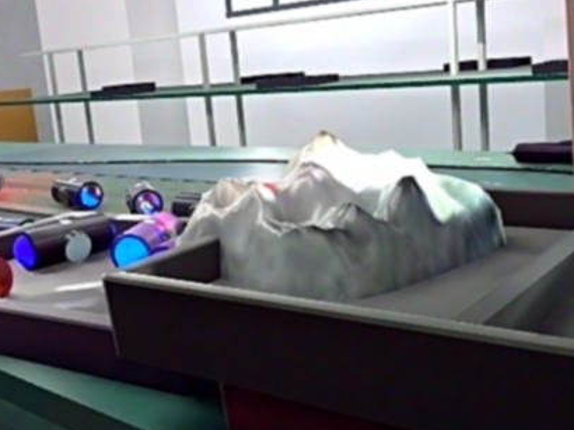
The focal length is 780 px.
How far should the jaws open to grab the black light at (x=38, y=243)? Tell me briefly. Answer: 4.4cm wide.
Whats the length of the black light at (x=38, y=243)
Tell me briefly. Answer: Somewhere around 11.1cm.
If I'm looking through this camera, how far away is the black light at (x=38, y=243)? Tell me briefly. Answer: It's 80.6cm away.
